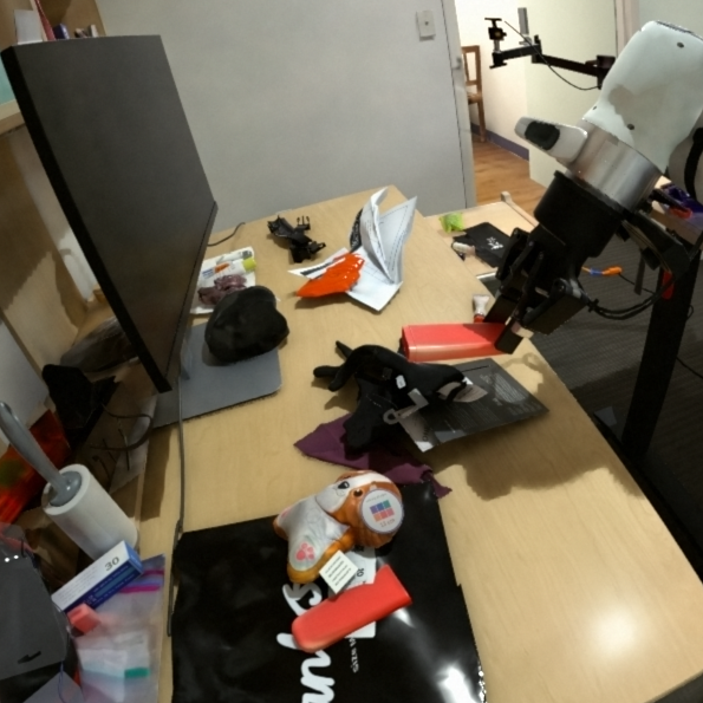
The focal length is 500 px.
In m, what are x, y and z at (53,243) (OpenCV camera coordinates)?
(-0.655, -0.248, 0.957)

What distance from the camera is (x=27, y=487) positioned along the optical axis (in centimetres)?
49.7

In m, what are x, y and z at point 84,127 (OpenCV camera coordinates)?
(-0.244, -0.209, 0.385)

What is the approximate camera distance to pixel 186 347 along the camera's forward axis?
2.549 ft

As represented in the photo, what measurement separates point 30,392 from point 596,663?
3.001 feet

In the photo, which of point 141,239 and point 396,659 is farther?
point 141,239

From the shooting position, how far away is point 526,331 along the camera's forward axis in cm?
44.6

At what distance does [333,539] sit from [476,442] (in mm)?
218

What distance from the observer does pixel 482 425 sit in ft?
1.747

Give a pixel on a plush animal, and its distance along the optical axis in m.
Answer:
(330, 512), 0.428 m

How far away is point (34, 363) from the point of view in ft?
2.590

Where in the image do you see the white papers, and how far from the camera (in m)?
(392, 235), 0.907 m

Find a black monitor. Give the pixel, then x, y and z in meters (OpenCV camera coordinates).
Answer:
[109,156], at (-0.240, -0.197, 0.435)

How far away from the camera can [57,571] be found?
462mm

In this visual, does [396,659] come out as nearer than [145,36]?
Yes

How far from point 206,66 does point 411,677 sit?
192.1 centimetres

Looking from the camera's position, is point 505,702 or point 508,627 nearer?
point 505,702

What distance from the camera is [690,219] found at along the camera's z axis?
75.8cm

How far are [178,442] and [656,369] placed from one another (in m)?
1.053

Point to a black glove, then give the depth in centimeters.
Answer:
(383, 397), 57.7 centimeters

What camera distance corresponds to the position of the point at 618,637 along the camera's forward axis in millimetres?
342
